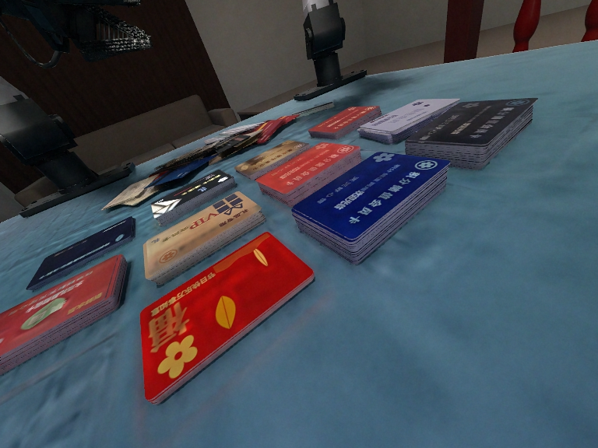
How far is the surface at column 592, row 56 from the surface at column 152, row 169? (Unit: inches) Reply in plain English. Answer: Around 25.6 inches.
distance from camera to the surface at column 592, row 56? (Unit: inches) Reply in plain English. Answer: That's 10.0 inches.
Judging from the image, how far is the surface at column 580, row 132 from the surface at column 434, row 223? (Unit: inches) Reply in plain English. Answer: About 5.2 inches apart.
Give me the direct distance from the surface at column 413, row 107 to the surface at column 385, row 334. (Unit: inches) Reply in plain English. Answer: It comes to 10.0 inches.
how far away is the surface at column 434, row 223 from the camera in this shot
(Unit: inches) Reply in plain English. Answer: It's 4.9 inches away.
